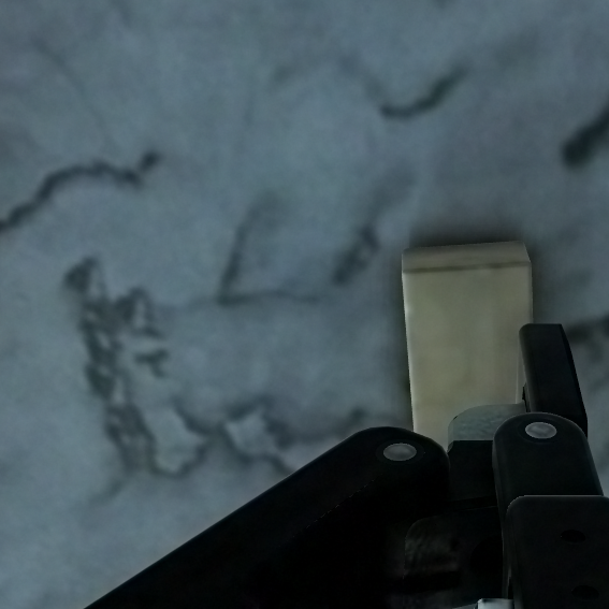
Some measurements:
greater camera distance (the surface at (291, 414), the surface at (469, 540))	surface at (291, 414)
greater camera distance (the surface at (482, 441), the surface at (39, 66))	surface at (39, 66)
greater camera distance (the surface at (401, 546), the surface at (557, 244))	surface at (557, 244)
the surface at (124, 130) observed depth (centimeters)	20
